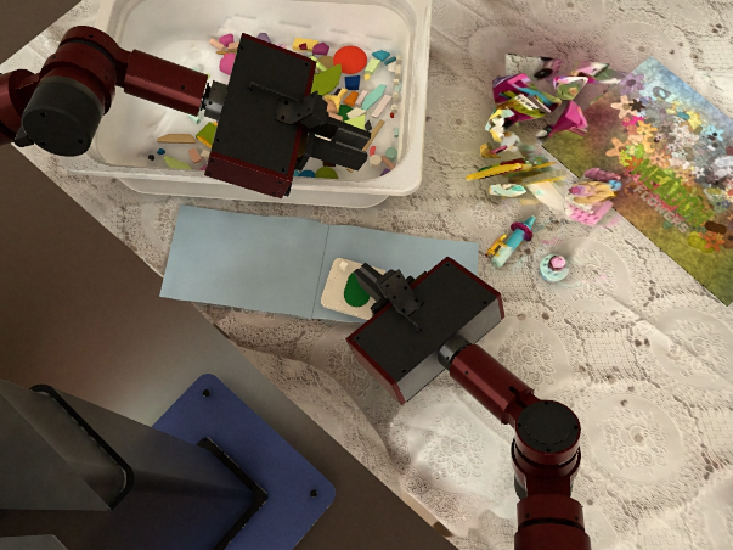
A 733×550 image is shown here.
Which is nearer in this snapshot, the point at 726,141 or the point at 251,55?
the point at 251,55

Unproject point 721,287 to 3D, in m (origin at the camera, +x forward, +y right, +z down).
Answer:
(0.772, 0.434, 0.016)

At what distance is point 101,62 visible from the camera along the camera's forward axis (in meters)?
0.58

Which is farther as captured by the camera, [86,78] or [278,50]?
[278,50]

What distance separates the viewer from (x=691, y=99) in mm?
871

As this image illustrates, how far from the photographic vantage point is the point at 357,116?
0.85 metres

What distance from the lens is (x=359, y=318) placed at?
0.76 meters

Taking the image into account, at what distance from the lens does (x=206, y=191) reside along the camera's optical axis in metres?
0.79

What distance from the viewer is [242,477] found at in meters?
1.36

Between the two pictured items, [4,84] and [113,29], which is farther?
[113,29]

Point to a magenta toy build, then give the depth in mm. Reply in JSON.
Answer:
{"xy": [500, 122], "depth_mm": 811}

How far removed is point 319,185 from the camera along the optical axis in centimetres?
72.3

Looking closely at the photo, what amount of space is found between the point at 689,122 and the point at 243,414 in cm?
105.0

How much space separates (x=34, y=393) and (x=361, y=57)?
588mm

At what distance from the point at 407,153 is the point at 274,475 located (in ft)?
2.95

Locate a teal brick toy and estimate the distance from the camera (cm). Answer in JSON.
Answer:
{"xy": [518, 235], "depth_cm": 78.4}

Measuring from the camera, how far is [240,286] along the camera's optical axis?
2.538 feet

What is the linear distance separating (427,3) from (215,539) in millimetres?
1065

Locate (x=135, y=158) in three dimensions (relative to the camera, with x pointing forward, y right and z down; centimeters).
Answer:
(83.8, -30.8, -15.4)
